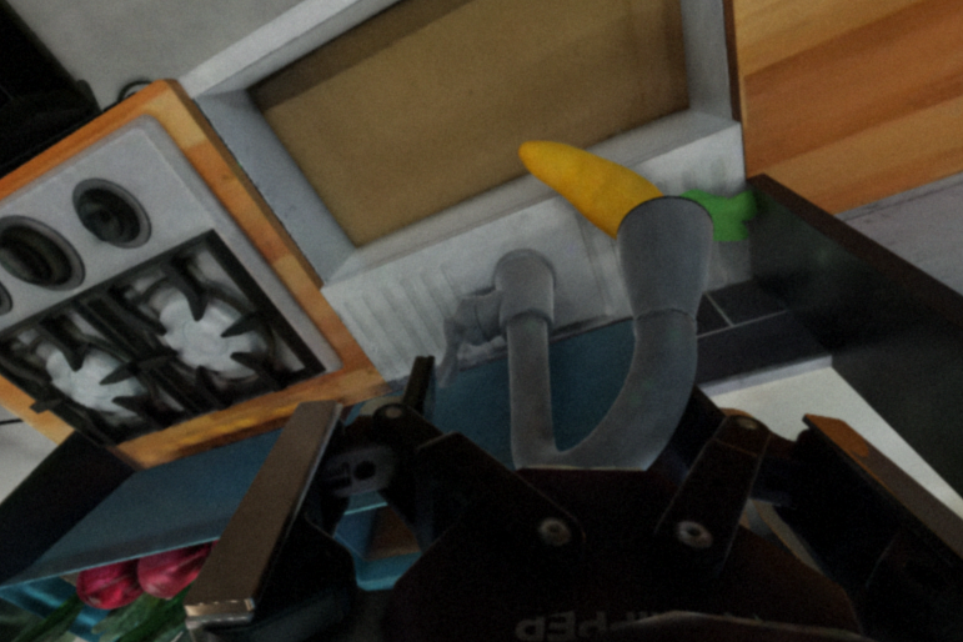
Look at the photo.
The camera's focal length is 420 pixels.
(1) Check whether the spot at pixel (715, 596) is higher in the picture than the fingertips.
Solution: No.
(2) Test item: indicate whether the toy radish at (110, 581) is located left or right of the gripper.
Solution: Left.
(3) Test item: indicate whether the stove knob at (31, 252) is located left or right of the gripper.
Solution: Left.
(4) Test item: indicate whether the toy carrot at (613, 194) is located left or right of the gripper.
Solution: Right.
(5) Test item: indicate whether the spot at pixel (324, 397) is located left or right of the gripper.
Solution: Left.
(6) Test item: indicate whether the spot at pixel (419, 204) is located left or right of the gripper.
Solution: Left.
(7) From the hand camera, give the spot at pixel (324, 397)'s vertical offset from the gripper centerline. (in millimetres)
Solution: 137 millimeters down.
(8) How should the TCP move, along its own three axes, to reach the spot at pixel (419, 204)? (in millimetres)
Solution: 83 millimeters left, 40 millimeters up and 265 millimeters forward.
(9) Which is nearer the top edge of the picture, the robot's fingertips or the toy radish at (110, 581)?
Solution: The robot's fingertips.
